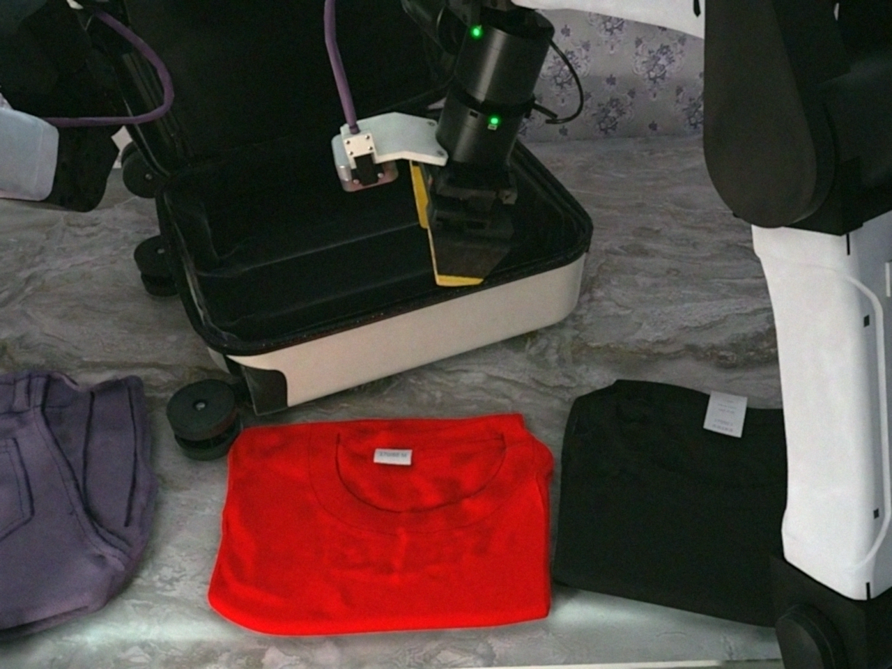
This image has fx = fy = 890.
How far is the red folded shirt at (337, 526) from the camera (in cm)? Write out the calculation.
Physical span ≈ 24.9 cm
Edge pixels: (221, 531), (549, 519)
Span in the image = sqrt((549 - 221)^2 + (531 - 519)^2) = 328 px
Depth = focal length * physical span / span in the image = 890 * 24.9 / 328 = 67.6 cm
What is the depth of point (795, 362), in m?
0.425
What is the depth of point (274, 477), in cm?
71.5
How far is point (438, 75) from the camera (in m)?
0.994
